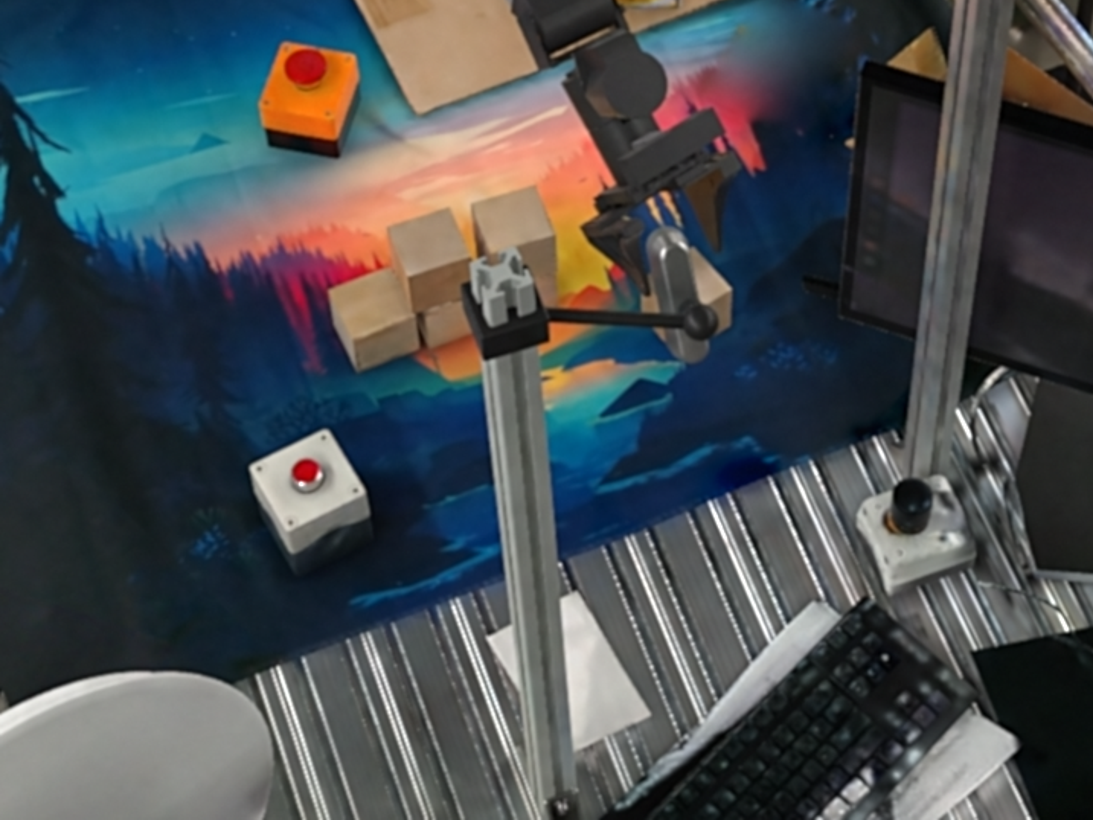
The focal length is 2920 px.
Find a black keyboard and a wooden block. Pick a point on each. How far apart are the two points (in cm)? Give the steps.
Black keyboard: pixel (855, 692), depth ≈ 240.2 cm
Wooden block: pixel (387, 317), depth ≈ 256.2 cm
Gap across the image ≈ 50.7 cm
Depth gap = 256.2 − 240.2 = 16.0 cm
Straight-line distance = √(gap across the image² + depth gap²) = √(50.7² + 16.0²) = 53.2 cm
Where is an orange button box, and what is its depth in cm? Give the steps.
Pixel: (322, 80)
Edges: (300, 152), (319, 48)
Size in pixels = √((319 − 300)² + (152 − 48)²) = 106 px
True size ≈ 10.3 cm
Distance = focal length × true size / size in pixels = 2920 × 10.3 / 106 = 283.7 cm
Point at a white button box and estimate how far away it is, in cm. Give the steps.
Pixel: (326, 529)
Edges: (285, 448), (339, 556)
Size in pixels = √((339 − 285)² + (556 − 448)²) = 121 px
True size ≈ 10.7 cm
Distance = focal length × true size / size in pixels = 2920 × 10.7 / 121 = 258.2 cm
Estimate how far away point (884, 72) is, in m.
2.18
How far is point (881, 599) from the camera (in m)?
2.49
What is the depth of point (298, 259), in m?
2.66
